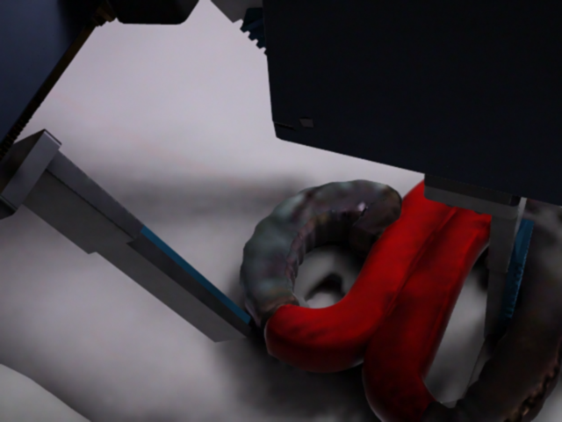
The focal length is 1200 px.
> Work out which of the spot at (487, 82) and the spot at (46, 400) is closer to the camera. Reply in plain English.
When the spot at (487, 82) and the spot at (46, 400) are compared by distance to the camera, the closer is the spot at (487, 82).
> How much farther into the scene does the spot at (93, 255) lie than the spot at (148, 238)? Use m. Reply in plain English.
The depth gap between the spot at (148, 238) and the farther spot at (93, 255) is 0.075 meters.
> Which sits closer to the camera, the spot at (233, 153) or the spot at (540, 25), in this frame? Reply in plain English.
Of the spot at (233, 153) and the spot at (540, 25), nearest the camera position is the spot at (540, 25).
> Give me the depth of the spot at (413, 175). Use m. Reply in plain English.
In this image, the depth of the spot at (413, 175) is roughly 0.441 meters.
